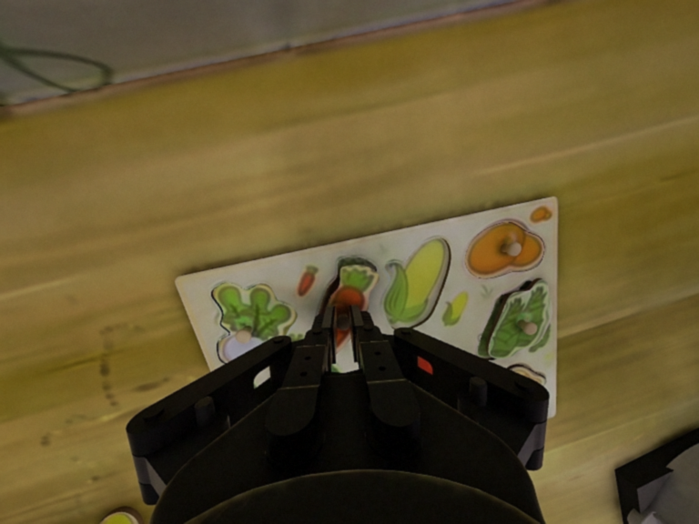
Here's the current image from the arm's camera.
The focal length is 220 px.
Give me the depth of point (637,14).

160 mm from the camera.

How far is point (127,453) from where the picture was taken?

Its depth is about 181 mm.

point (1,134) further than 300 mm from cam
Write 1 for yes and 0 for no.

0

